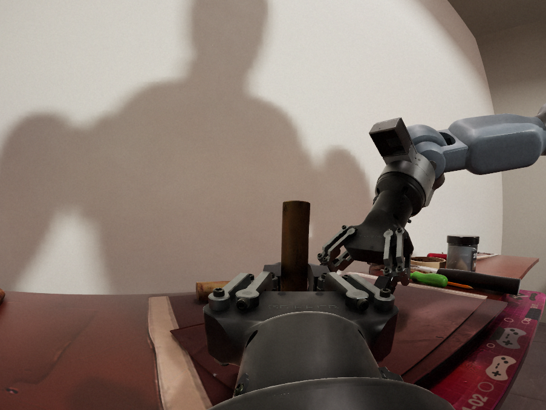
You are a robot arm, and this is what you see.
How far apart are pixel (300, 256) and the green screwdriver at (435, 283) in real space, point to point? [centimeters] Roughly 29.7 centimeters
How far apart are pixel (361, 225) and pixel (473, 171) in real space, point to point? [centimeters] Roughly 21.1 centimeters
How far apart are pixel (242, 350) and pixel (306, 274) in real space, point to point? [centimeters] Roughly 12.7 centimeters
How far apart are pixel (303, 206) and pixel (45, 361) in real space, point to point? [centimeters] Roughly 24.6 centimeters
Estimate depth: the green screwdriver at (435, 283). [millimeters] Roughly 361 millimeters
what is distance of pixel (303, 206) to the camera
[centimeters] Roughly 21.0 centimeters
